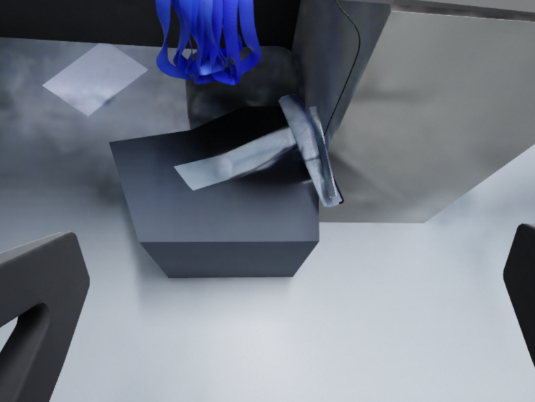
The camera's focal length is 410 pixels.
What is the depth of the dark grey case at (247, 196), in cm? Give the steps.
Actual span ≈ 34.2 cm
Endpoints: (134, 227), (333, 174)
Apparent span = √((333 − 134)² + (227 − 174)²) = 206 px
Depth = focal length × actual span / apparent span = 410 × 34.2 / 206 = 68.1 cm
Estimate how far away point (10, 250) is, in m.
0.07
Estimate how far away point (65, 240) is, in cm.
8.1
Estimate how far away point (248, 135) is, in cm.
77.9
